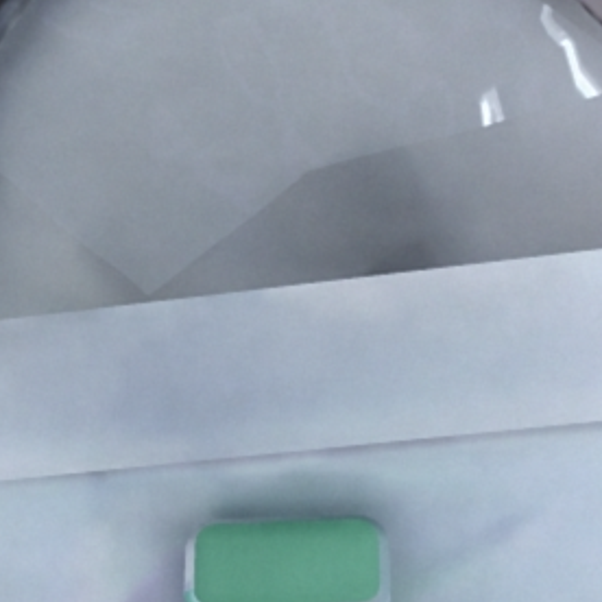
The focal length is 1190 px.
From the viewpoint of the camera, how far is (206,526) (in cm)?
11.4

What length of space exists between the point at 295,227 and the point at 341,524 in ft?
0.404

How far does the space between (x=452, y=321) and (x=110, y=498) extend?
0.119 ft

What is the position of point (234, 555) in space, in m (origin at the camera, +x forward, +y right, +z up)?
(0.112, -0.006, -0.024)

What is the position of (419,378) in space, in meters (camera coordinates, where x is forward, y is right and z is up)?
(0.107, 0.011, -0.007)

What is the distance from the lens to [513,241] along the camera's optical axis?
228mm

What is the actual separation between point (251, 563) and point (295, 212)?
0.413 feet

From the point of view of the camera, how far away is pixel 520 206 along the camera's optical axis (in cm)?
22.6

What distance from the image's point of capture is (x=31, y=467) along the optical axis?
10.9cm

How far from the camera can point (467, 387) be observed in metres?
0.106

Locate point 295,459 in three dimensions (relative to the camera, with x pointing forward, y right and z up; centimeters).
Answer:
(10.6, 0.0, -1.4)

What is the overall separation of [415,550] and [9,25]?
130 mm

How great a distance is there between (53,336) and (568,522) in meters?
0.054

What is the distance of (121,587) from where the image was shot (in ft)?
0.424

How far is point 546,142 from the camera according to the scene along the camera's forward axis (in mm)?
222

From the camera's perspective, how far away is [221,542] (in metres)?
0.113

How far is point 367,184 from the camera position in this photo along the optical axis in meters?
0.227
